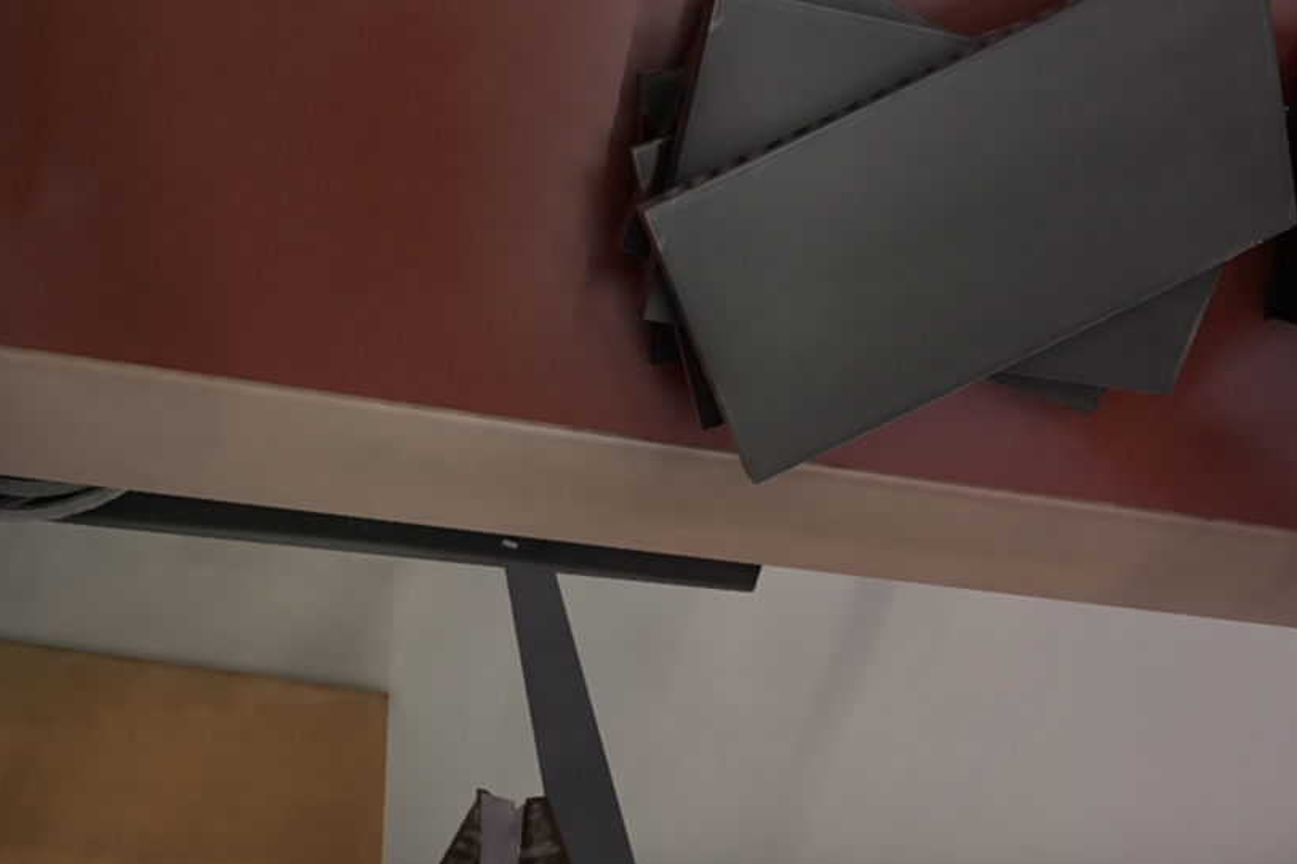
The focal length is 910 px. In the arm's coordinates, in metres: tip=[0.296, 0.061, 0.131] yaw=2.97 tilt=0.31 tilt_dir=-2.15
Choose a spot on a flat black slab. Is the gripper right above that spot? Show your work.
Flat black slab: pixel (982, 242)
Spot straight below the gripper: (450, 347)
Offset right in the picture ≈ 0.143 m
Offset up in the picture ≈ 0.038 m
Picture right, in the arm's axes = (cos(yaw), sin(yaw)) = (cos(2.97), sin(2.97)) = (-0.985, 0.171)
Picture up, in the arm's axes = (-sin(yaw), cos(yaw)) = (-0.171, -0.985)
Move = offset right * picture right + offset up * picture up = 0.143 * (-0.985, 0.171) + 0.038 * (-0.171, -0.985) = (-0.147, -0.013) m
Goal = tip + move = (0.296, 0.061) + (-0.147, -0.013) = (0.149, 0.048) m
Distance to move = sqrt((-0.147)^2 + (-0.013)^2) = 0.148 m
Lined up (within 0.02 m)? 0.148 >= 0.02, so no
